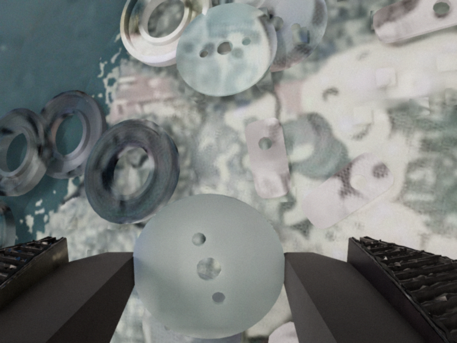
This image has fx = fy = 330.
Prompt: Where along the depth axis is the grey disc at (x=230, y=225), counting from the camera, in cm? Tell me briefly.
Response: Looks like 9.2cm.

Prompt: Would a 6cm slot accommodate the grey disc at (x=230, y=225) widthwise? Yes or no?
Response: Yes.

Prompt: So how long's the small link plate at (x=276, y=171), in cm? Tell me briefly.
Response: close to 3.4cm

